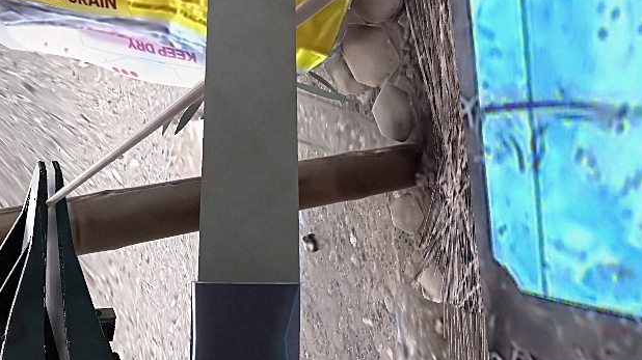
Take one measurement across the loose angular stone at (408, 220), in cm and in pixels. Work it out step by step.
Physical span ≈ 6.5 cm
Endpoints: (396, 197), (416, 233)
Span in pixels = √((416 - 396)² + (233 - 197)²) = 41 px
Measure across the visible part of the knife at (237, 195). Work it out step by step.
Physical span ≈ 1.8 cm
Endpoints: (200, 195), (298, 196)
Span in pixels = √((298 - 200)² + (196 - 195)²) = 98 px
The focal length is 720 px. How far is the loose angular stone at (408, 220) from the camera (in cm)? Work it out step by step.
Distance from the camera = focal length × physical span / span in pixels = 720 × 6.5 / 41 = 114.1 cm
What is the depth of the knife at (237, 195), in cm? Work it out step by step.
Distance from the camera = focal length × physical span / span in pixels = 720 × 1.8 / 98 = 13.2 cm
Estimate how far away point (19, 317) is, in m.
0.32
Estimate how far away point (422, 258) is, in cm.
115.6
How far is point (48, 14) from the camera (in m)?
0.99
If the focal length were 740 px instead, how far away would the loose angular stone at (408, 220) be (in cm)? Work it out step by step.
Distance from the camera = focal length × physical span / span in pixels = 740 × 6.5 / 41 = 117.3 cm
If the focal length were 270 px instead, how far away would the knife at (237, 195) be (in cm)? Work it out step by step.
Distance from the camera = focal length × physical span / span in pixels = 270 × 1.8 / 98 = 5.0 cm
